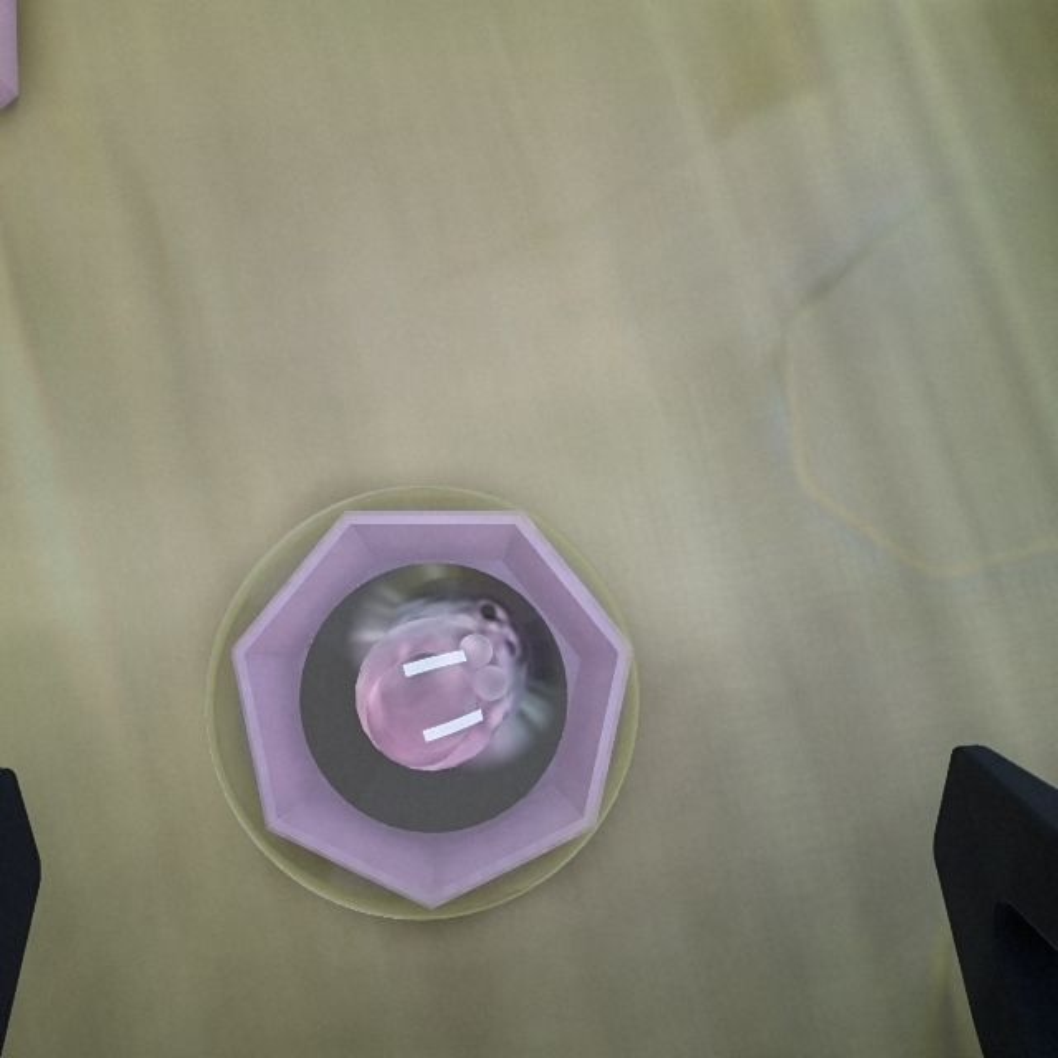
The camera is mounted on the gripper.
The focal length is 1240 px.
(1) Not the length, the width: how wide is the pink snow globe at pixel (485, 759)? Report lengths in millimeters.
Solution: 41 millimetres
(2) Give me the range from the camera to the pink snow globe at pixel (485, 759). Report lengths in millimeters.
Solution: 107 millimetres
